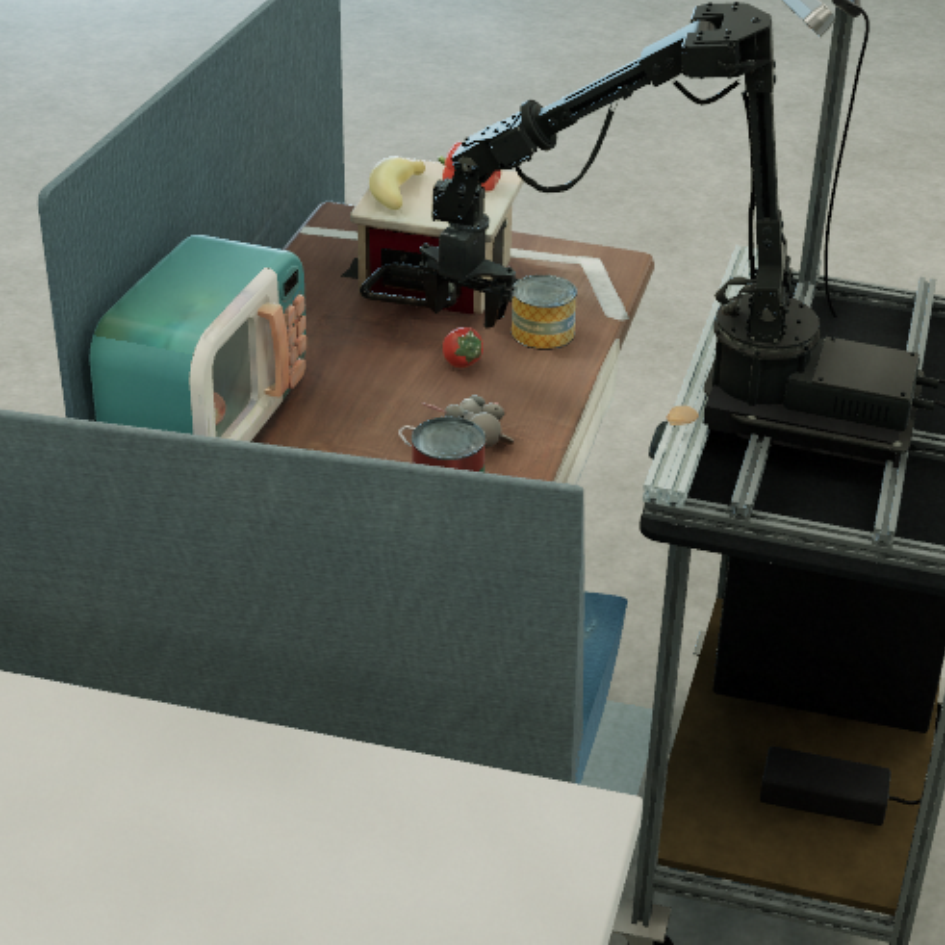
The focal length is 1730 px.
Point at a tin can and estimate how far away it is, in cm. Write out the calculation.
Location: (555, 301)
Endpoints: (544, 275), (544, 350)
Apparent size = 350 - 275 = 75 px
True size ≈ 8.1 cm
Distance = focal length × true size / apparent size = 1730 × 8.1 / 75 = 186.8 cm
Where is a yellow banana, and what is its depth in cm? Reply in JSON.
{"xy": [385, 195], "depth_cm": 176.8}
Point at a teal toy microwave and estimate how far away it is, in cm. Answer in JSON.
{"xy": [235, 366], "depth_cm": 153.9}
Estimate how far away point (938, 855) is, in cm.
211.4
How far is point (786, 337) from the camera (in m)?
1.640
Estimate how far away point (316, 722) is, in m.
1.567
